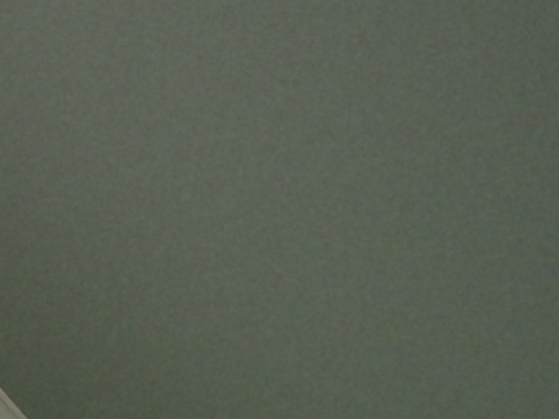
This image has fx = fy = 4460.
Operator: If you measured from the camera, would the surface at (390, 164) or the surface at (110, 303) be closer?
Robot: surface at (390, 164)
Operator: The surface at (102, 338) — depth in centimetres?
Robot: 50.3
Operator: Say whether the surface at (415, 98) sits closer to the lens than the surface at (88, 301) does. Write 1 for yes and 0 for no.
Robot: 1
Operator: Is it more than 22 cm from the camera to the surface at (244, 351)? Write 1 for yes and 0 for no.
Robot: 1
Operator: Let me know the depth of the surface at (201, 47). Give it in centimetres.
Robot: 45.3
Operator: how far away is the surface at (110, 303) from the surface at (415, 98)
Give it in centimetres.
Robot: 8.8
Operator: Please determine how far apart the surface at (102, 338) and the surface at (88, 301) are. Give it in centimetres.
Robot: 0.5
